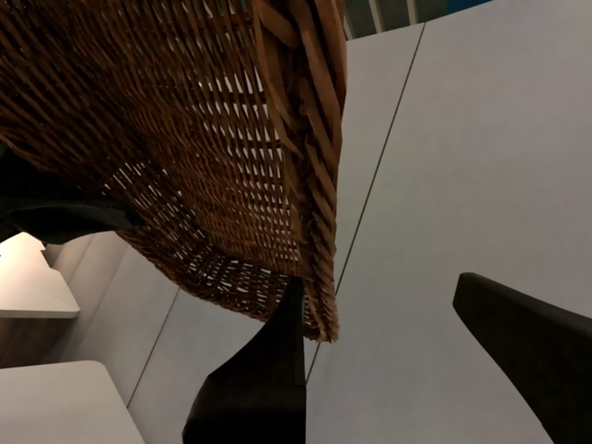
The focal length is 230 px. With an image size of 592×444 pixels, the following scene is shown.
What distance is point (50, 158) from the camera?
142 millimetres

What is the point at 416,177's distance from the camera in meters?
0.388

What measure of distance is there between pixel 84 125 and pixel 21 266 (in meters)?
1.473

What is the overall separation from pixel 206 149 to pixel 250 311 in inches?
6.85

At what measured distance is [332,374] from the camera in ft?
1.151

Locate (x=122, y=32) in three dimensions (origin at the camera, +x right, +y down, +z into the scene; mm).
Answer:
(-78, -85, 105)

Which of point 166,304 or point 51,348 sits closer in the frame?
point 166,304

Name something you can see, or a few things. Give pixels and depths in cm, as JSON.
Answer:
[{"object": "brown wicker basket", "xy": [290, 33], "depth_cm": 3.9}]

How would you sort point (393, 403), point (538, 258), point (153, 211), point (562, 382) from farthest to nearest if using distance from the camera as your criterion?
1. point (393, 403)
2. point (538, 258)
3. point (153, 211)
4. point (562, 382)

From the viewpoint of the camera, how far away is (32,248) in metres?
1.349

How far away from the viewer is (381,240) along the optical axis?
38.2 centimetres

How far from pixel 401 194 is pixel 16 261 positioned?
1669 millimetres

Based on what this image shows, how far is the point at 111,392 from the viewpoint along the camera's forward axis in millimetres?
584

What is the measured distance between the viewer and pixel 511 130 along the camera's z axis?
33.7 cm

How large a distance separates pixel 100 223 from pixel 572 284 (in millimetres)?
448

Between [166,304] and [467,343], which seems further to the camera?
[166,304]

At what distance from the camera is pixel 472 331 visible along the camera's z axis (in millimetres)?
110

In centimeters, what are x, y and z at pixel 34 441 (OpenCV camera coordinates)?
(-46.7, 39.3, 41.8)
